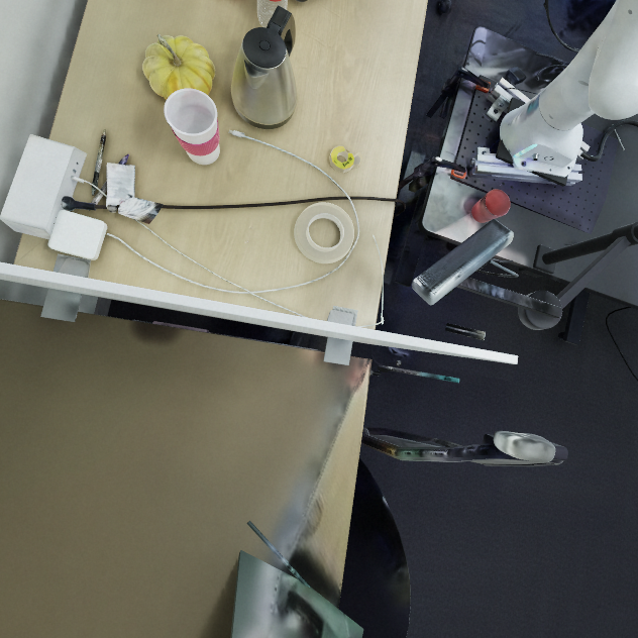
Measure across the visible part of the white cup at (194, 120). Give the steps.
Actual size: about 16.3 cm
Opposite edges: (177, 90), (217, 158)
Size in the image = sqrt((217 - 177)^2 + (158 - 90)^2) = 79 px
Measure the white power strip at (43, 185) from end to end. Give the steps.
Actual size: about 18.7 cm
Opposite edges: (26, 234), (59, 142)
Size in the image = sqrt((59 - 26)^2 + (234 - 142)^2) = 98 px
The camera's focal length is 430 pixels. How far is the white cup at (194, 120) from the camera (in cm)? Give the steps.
Depth = focal length * actual size / size in the image = 430 * 16.3 / 79 = 88.7 cm
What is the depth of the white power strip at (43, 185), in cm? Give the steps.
Depth = focal length * actual size / size in the image = 430 * 18.7 / 98 = 82.1 cm
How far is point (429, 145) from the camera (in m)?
1.964
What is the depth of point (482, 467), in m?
1.866
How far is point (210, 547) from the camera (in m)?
0.853
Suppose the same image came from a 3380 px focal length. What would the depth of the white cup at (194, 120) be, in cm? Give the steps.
Depth = focal length * actual size / size in the image = 3380 * 16.3 / 79 = 697.4 cm
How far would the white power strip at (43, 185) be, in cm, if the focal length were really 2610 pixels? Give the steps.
Depth = focal length * actual size / size in the image = 2610 * 18.7 / 98 = 498.0 cm
